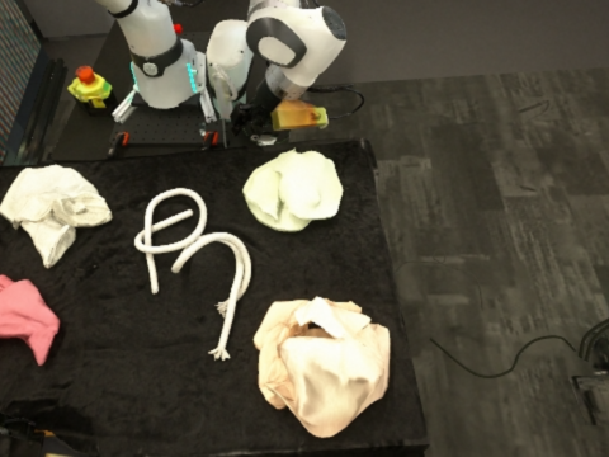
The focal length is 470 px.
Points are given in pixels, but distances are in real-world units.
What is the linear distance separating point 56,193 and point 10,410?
398mm

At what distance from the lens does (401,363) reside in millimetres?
729

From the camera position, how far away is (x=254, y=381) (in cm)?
71.5

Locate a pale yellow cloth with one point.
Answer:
[300, 184]

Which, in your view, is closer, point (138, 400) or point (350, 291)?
point (138, 400)

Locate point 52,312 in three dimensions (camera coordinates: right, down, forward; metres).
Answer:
(-0.431, 0.145, 0.768)

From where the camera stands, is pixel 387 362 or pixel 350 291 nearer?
pixel 387 362

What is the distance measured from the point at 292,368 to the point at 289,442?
0.371 feet

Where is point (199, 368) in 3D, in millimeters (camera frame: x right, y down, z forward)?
(-166, 222, 728)

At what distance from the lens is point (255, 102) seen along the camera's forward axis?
0.987m

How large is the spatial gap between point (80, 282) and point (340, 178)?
53.1cm

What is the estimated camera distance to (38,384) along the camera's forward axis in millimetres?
717

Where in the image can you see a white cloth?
(45, 197)

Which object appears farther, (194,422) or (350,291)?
(350,291)

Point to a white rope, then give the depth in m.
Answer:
(202, 222), 0.862 m

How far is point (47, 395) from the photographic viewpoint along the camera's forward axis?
2.312 feet

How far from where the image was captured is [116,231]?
87.7cm

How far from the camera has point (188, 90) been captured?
1132 millimetres

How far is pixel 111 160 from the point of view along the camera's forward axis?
98.4 cm

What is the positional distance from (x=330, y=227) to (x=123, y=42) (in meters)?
0.964

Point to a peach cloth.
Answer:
(350, 351)
